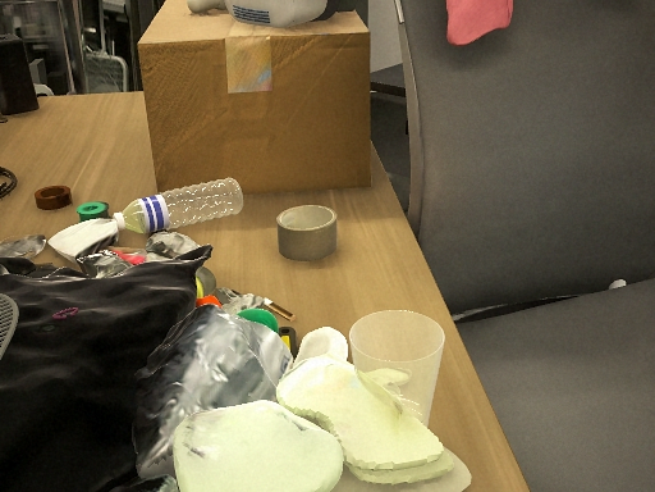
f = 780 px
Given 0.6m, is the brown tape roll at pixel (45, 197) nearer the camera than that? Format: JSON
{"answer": false}
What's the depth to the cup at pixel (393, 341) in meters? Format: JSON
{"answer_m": 0.77}
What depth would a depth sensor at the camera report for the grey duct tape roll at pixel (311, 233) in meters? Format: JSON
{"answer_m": 1.07}
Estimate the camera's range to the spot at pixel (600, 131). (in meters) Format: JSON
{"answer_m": 1.22}
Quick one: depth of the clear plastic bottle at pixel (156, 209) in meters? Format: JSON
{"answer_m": 1.15}
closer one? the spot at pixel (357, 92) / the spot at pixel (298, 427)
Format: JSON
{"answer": "spot at pixel (298, 427)"}
